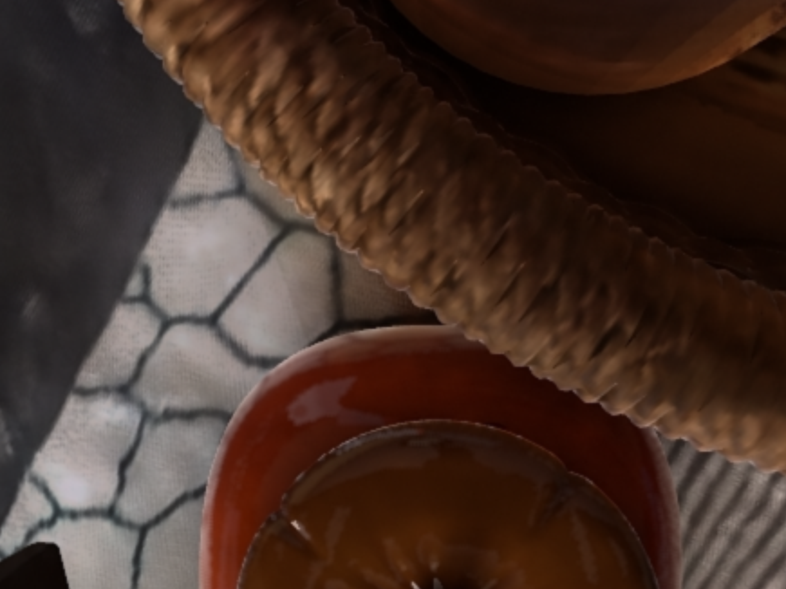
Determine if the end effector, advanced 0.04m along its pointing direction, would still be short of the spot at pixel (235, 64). No.
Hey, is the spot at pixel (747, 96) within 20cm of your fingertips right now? Yes.
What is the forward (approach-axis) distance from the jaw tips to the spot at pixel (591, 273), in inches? I'd say 0.7in.
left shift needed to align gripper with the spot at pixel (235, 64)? Yes.
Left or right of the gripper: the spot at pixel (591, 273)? Confirmed: right.
